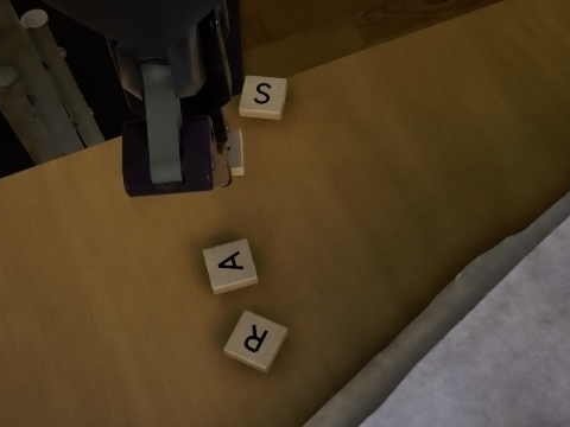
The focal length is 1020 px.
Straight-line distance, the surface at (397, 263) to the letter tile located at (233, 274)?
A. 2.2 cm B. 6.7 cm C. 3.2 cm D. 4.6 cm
B. 6.7 cm
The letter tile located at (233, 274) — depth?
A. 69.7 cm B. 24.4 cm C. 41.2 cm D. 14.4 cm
C. 41.2 cm
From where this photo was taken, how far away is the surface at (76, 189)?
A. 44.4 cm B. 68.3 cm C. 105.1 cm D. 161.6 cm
A. 44.4 cm
